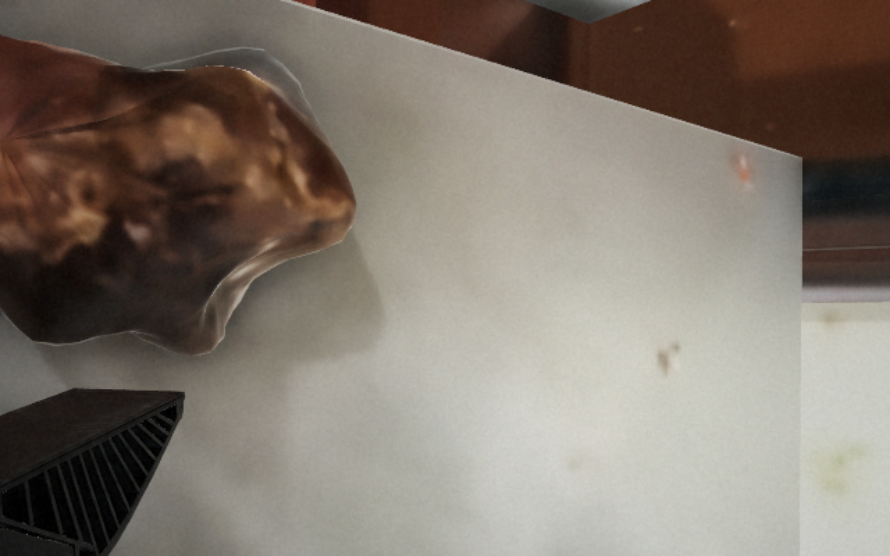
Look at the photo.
(1) How far left or right of the fingertips is the point at column 341, row 235, in centimetres? A rough figure will do. Answer in a sentence.
Solution: The side offset from the fingertips to the point at column 341, row 235 works out to 3 cm right.
(2) Relative to the gripper, where exactly is the point at column 249, row 66: left/right, above/below, ahead/behind, in centimetres? A rough figure will do. Answer in a sentence.
Solution: In gripper coordinates, the offset from the fingertips to the point at column 249, row 66 is 0 cm right, 4 cm up and 4 cm forward.
(3) By how much should the gripper move forward to bring its tips level with the point at column 341, row 235, in centimetres? A rough figure will do. Answer in a sentence.
Solution: The forward offset of the point at column 341, row 235 from the gripper's fingertips along the tool axis is 4 cm.
(4) my fingertips and the point at column 296, row 89, less than 8 cm apart?
Solution: yes
